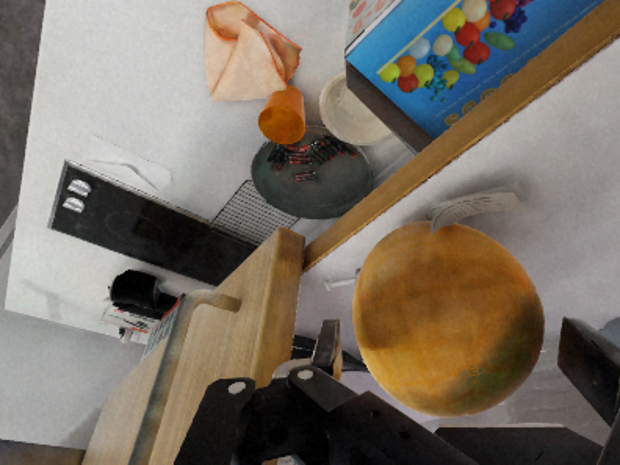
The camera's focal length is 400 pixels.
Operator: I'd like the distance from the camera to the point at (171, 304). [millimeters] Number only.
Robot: 1373
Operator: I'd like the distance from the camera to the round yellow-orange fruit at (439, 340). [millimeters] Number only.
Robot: 134
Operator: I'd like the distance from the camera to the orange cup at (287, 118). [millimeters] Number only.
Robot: 755
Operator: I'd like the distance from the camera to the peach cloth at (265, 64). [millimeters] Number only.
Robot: 677
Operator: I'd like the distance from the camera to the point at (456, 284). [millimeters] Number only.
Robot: 139
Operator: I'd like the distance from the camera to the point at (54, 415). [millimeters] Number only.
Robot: 1568
